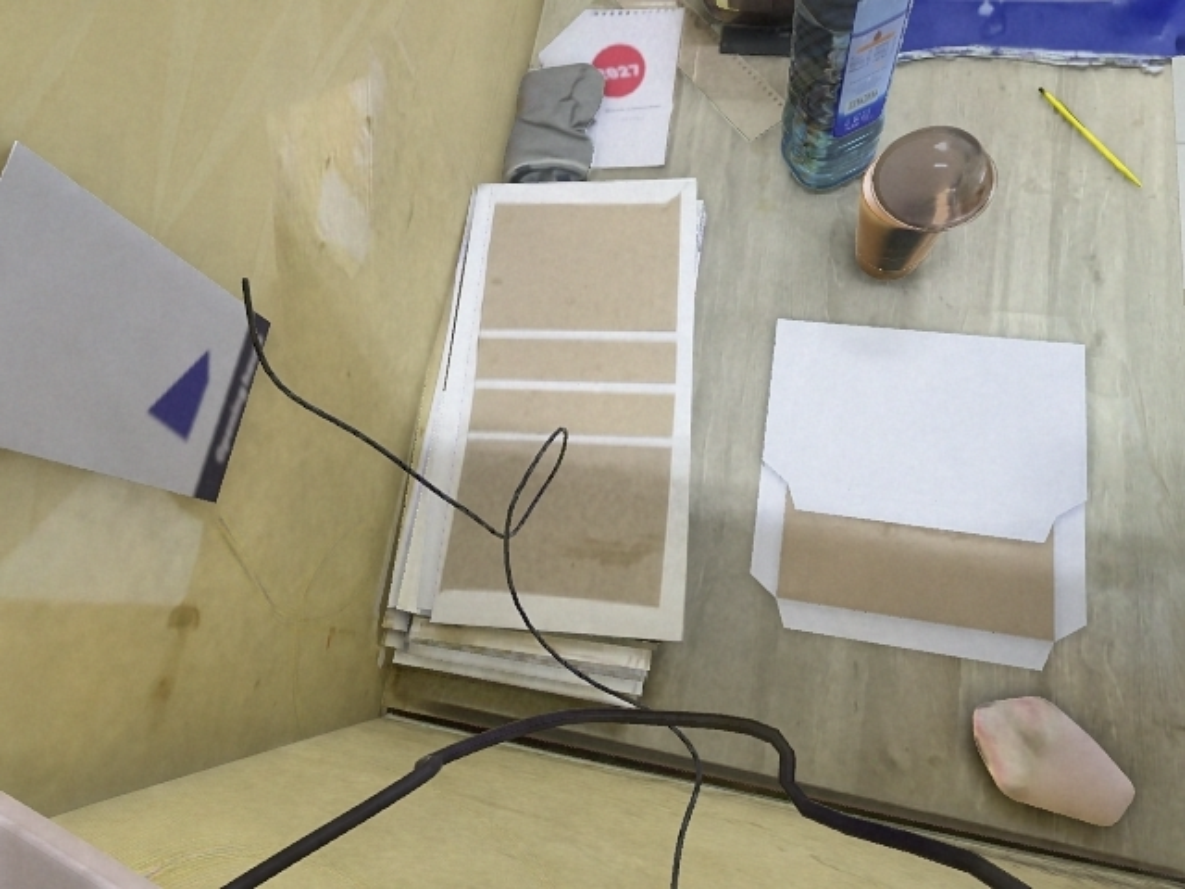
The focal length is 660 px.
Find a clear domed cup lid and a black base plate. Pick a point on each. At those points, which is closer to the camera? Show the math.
Clear domed cup lid: pixel (921, 165), depth ≈ 48.8 cm
Black base plate: pixel (758, 36), depth ≈ 71.1 cm
Comparison: 48.8 < 71.1
Closer: clear domed cup lid
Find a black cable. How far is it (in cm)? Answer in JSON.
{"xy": [336, 830], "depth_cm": 17.3}
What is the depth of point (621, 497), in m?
0.543
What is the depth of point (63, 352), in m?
0.264
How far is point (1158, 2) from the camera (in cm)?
64.9
